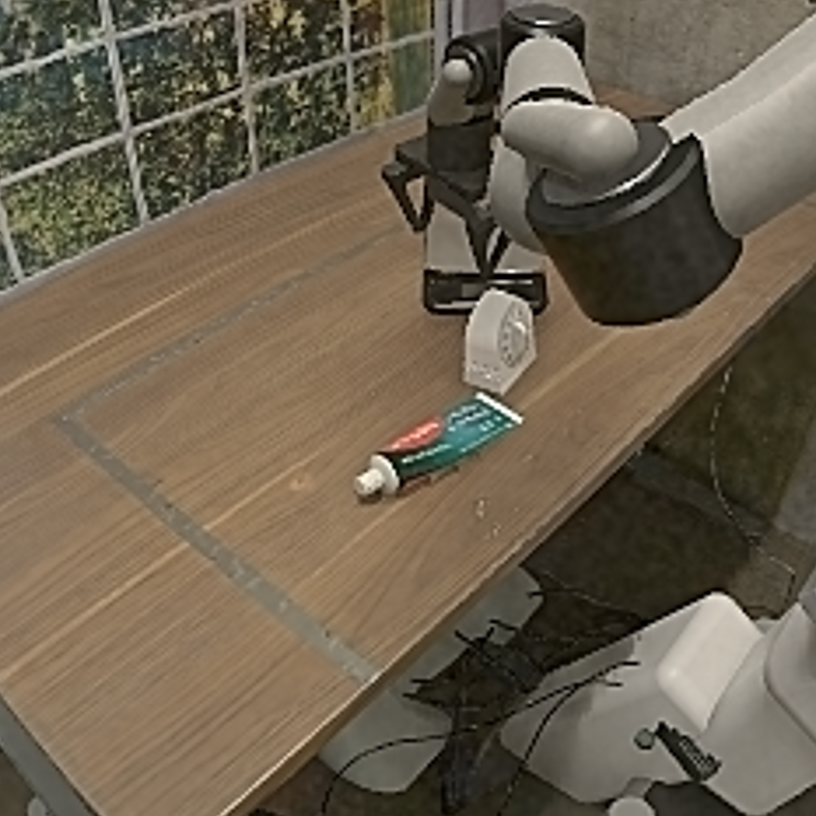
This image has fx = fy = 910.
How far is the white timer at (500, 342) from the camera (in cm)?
91.9
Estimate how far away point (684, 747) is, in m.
1.19
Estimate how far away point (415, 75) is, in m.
1.47
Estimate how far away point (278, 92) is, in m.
1.25
